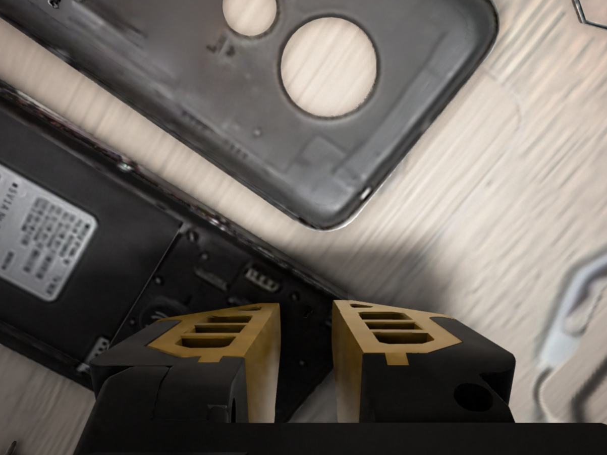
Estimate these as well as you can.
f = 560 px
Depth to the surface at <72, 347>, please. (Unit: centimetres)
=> ~17 centimetres
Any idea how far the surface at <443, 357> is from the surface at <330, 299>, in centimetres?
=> ~7 centimetres
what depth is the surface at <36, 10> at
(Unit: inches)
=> ~5 inches
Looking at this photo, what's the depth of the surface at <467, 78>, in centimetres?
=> ~14 centimetres
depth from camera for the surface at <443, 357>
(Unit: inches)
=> ~4 inches
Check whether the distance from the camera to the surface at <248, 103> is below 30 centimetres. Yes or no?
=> yes
